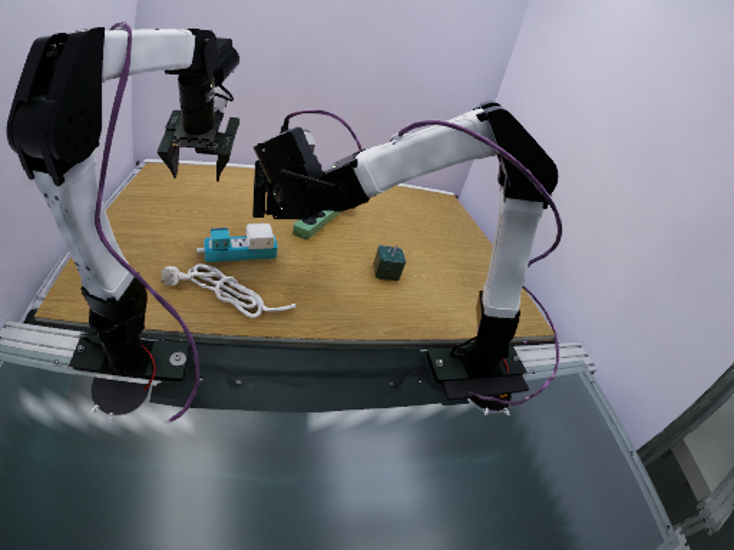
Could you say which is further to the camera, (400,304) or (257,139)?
(257,139)

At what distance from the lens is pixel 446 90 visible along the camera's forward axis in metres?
1.057

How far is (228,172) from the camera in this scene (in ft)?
3.367

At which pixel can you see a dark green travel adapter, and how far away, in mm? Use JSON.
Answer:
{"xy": [392, 255], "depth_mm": 752}

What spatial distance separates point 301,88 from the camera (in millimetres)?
976

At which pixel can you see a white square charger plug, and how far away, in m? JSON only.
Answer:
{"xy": [264, 234], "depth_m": 0.704}

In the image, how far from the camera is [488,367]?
588 mm

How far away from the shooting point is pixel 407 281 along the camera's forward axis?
790 millimetres

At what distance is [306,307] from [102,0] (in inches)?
35.74

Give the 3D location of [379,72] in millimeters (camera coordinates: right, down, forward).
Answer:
(38, -634, 986)

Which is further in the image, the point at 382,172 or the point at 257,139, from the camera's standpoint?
the point at 257,139

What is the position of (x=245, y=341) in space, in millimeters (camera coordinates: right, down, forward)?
(-204, 113, 569)

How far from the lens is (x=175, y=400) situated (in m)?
0.434

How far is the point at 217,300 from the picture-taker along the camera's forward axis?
61.0 cm

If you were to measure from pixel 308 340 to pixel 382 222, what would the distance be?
481 mm

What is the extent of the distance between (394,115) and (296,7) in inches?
18.74

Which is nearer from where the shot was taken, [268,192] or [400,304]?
[268,192]

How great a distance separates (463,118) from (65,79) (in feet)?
1.376

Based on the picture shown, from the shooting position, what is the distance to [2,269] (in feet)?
1.304

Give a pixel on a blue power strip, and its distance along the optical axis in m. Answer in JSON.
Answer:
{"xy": [238, 254], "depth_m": 0.698}
